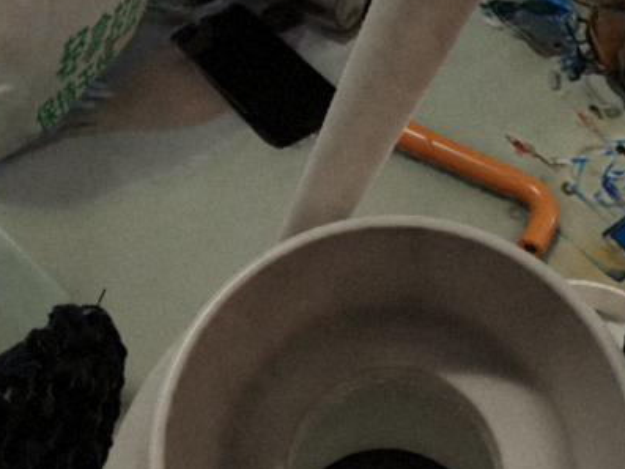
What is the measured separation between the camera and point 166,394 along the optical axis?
0.095m

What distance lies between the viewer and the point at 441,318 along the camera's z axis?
0.130 m

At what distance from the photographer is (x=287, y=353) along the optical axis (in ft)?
0.427

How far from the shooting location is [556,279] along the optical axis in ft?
0.322

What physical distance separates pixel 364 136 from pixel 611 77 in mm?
488

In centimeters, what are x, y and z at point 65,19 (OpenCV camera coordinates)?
(-18.9, -16.5, 51.5)

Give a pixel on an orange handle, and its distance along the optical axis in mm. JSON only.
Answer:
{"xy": [542, 225], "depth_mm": 476}

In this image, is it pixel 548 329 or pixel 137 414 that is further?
pixel 137 414

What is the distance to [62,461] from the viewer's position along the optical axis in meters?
0.089

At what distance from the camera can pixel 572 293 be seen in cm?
9.7

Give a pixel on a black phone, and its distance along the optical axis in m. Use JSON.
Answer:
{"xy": [257, 49], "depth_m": 0.617}

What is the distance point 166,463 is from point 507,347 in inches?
2.66

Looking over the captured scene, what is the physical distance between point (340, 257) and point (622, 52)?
0.551 meters

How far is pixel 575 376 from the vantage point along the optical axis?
0.341 feet

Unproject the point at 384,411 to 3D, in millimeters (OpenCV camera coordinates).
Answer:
(40, 97, 346)

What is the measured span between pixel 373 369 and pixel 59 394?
0.211ft

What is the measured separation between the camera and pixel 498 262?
0.343 feet
